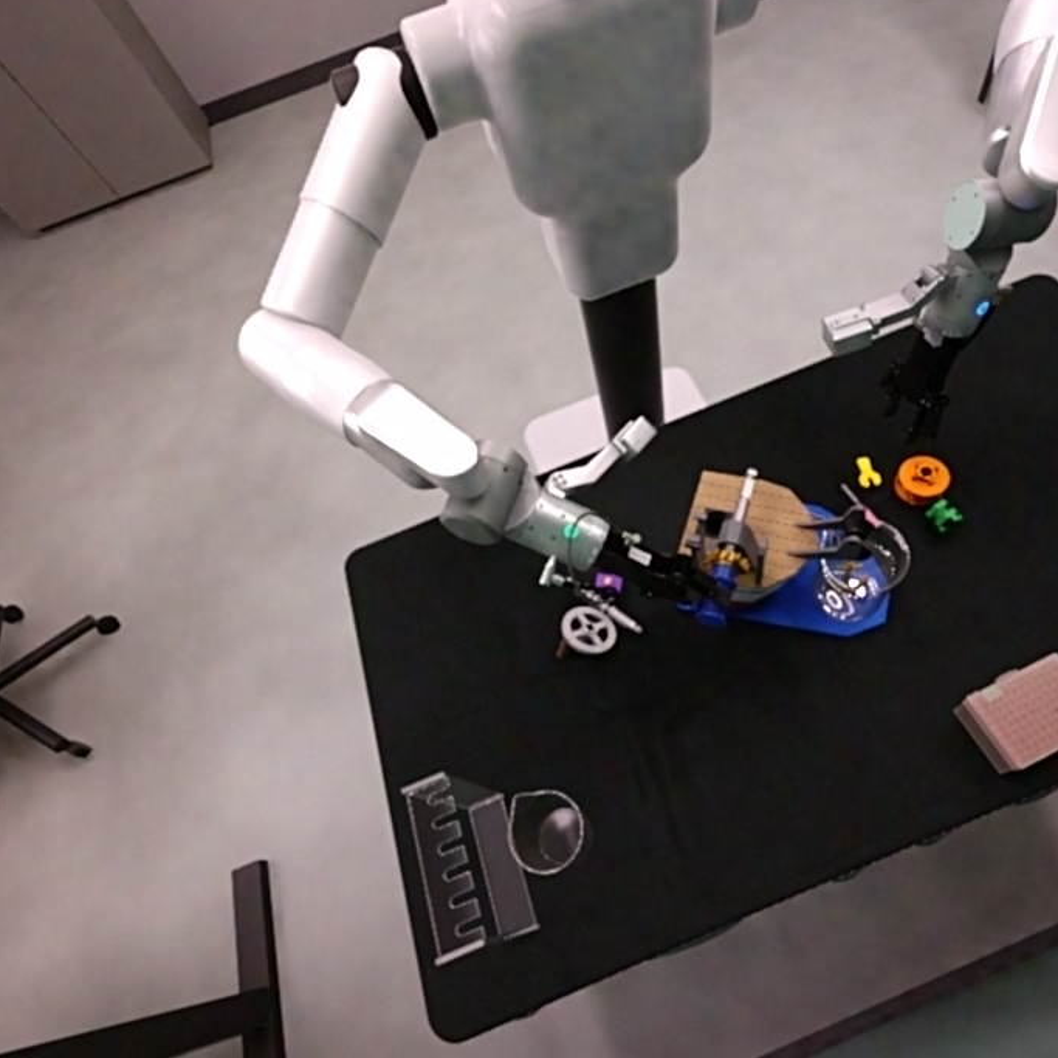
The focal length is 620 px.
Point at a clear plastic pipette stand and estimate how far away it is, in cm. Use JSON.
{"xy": [482, 801], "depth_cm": 73.5}
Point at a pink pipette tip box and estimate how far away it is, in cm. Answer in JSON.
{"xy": [1030, 727], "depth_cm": 65.5}
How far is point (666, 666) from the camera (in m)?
0.797
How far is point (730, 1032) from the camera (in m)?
1.224
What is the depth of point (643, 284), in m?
0.952
